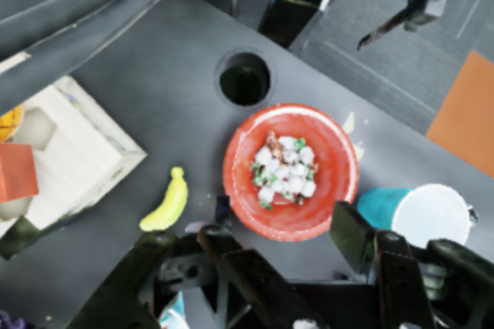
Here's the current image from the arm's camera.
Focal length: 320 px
Please give the horizontal and the vertical move that line up the jaws with the yellow banana @ (150, 223). A rough figure will do. Use a full sentence. Answer: The planar move that aligns the end effector with the yellow banana @ (150, 223) is 0.13 m left and 0.12 m down.
I want to know the distance between the gripper fingertips and the red bowl @ (323, 131). A rough figure will do. Use a full sentence. Answer: Measured from the fingertips, the red bowl @ (323, 131) is 0.27 m away.
How far forward along the tool axis does the yellow banana @ (150, 223) sit relative to the gripper's fingertips? A rough figure will do. Use a full sentence. Answer: The forward distance from the fingertips along the gripper's pointing direction to the yellow banana @ (150, 223) is 0.22 m.
